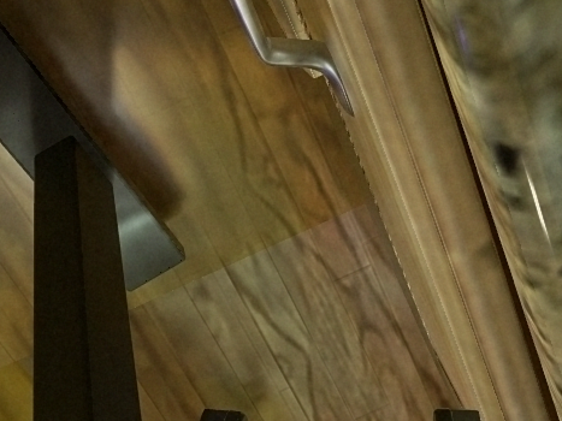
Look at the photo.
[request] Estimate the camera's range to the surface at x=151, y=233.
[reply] The image puts the surface at x=151, y=233 at a depth of 116.3 cm.
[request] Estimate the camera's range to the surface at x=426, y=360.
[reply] The image puts the surface at x=426, y=360 at a depth of 145.4 cm.
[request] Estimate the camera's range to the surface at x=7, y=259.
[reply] The image puts the surface at x=7, y=259 at a depth of 123.2 cm.
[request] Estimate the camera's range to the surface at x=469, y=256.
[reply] The image puts the surface at x=469, y=256 at a depth of 28.6 cm.
